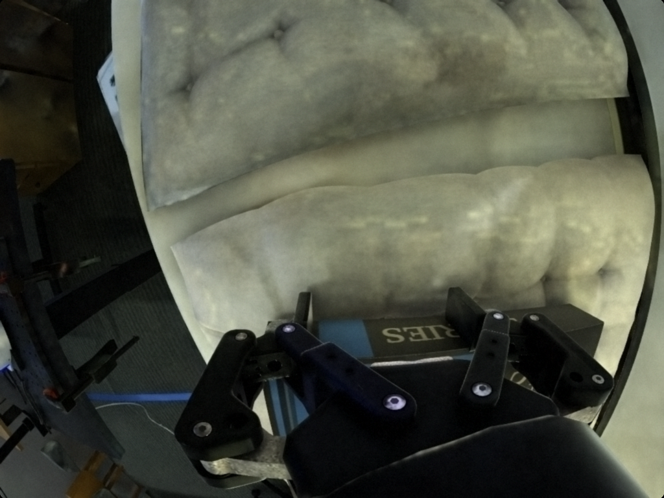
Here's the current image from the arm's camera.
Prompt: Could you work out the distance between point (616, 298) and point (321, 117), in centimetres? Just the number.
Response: 27.9

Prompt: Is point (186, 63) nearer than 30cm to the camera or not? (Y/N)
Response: Y.

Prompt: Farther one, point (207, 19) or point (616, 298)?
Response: point (616, 298)

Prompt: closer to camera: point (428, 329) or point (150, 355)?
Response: point (428, 329)

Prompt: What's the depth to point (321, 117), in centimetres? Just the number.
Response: 15.1

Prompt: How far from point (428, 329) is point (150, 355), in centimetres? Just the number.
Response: 145.7

